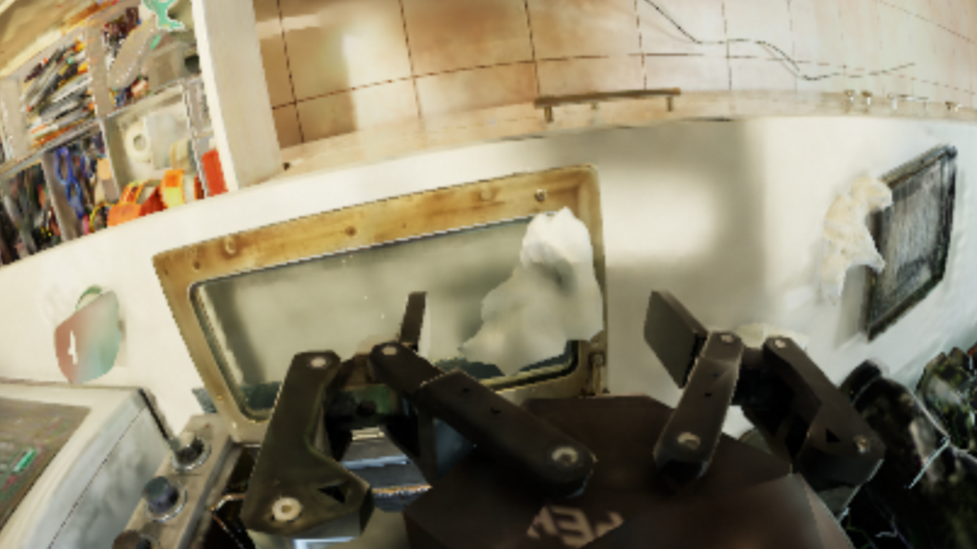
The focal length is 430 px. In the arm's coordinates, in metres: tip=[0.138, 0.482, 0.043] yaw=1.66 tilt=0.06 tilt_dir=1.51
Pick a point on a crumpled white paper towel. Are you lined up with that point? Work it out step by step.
Crumpled white paper towel: pixel (538, 312)
Where the gripper would land: (492, 216)
Gap right in the image ≈ 0.029 m
Gap up in the image ≈ -0.057 m
Image right, in the arm's axes = (cos(yaw), sin(yaw)) = (cos(1.66), sin(1.66)) = (-0.089, 0.996)
Image up, in the arm's axes = (-sin(yaw), cos(yaw)) = (-0.996, -0.089)
Move = gap right * image right + gap up * image up = 0.029 * (-0.089, 0.996) + (-0.057) * (-0.996, -0.089) = (0.054, 0.034) m
Goal = tip + move = (0.138, 0.482) + (0.054, 0.034) = (0.192, 0.516) m
Distance to move = sqrt(0.054^2 + 0.034^2) = 0.064 m
Lined up (within 0.02 m)? 0.064 >= 0.02, so no
